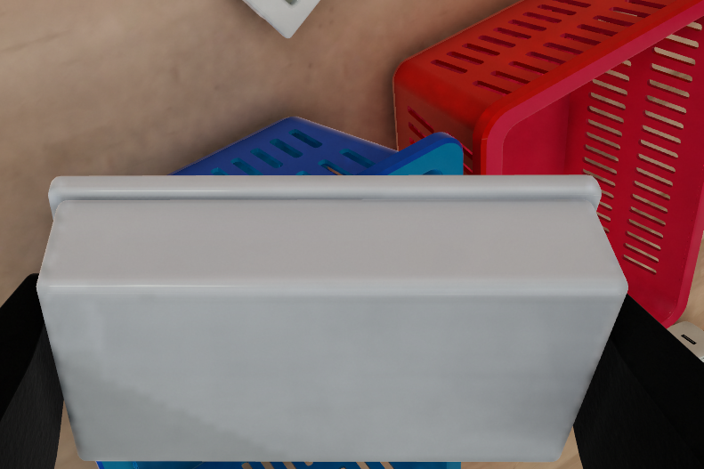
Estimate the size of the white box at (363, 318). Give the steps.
True size ~ 5.5 cm
Edges: (43, 319), (616, 318)
Size in the image = sqrt((616 - 43)**2 + (319 - 318)**2) = 573 px
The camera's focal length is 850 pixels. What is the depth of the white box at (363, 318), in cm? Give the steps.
Distance = focal length * true size / size in the image = 850 * 5.5 / 573 = 8.2 cm
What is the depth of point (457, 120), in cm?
24.2
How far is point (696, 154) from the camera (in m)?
0.298
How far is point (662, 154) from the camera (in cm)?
30.9
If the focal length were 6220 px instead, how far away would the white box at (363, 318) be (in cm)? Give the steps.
Distance = focal length * true size / size in the image = 6220 * 5.5 / 573 = 59.7 cm
